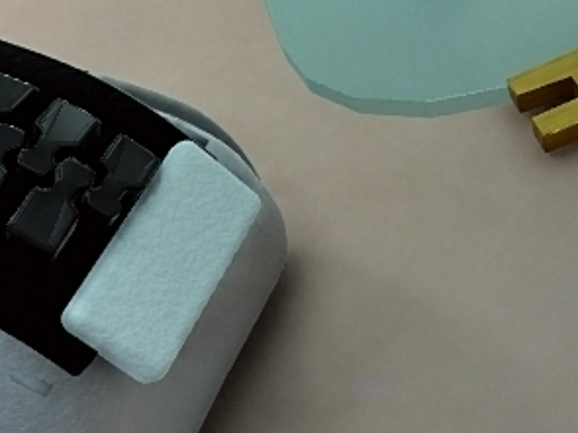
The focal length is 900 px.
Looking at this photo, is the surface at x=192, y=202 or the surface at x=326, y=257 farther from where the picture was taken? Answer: surface at x=326, y=257
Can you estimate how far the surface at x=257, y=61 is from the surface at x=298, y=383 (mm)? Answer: 100
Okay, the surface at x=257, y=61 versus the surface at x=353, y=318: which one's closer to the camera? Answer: surface at x=353, y=318
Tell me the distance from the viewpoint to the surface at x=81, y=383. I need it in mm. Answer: 111
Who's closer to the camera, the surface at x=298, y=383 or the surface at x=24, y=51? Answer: surface at x=24, y=51
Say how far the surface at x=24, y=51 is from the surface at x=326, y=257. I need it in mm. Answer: 74
